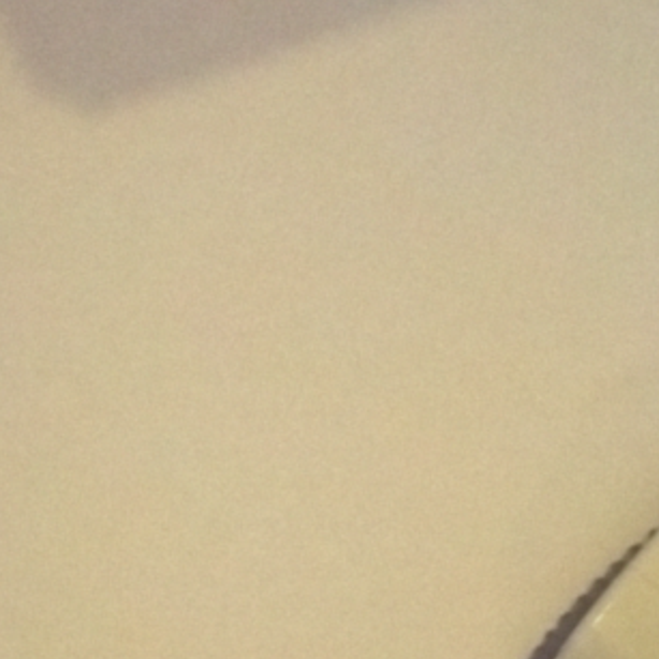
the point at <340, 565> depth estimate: 539mm
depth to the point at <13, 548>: 539mm
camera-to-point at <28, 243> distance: 556mm
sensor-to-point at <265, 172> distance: 561mm
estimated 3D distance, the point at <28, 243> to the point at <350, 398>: 42mm
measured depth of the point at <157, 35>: 568mm
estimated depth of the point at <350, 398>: 548mm
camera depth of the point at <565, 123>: 564mm
